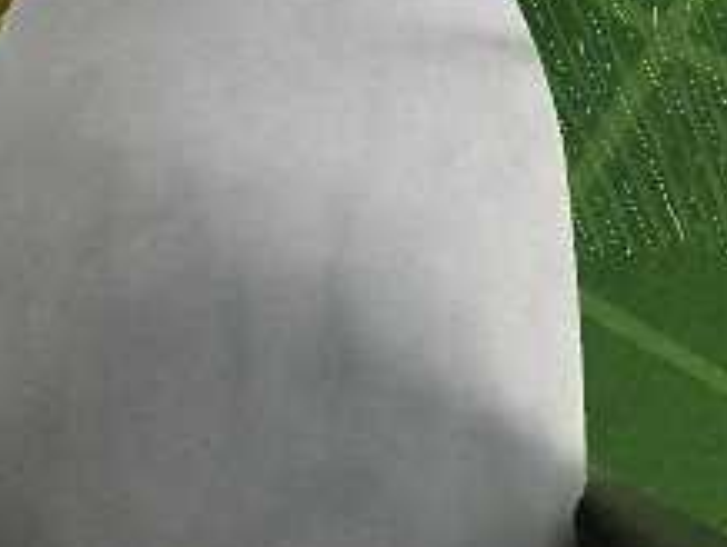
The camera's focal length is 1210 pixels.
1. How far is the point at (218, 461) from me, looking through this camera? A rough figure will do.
About 0.08 meters.
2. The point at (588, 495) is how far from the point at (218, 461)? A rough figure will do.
About 0.03 meters.
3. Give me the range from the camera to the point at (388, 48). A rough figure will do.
About 0.09 meters.
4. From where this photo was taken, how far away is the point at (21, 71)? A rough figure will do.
About 0.09 meters.
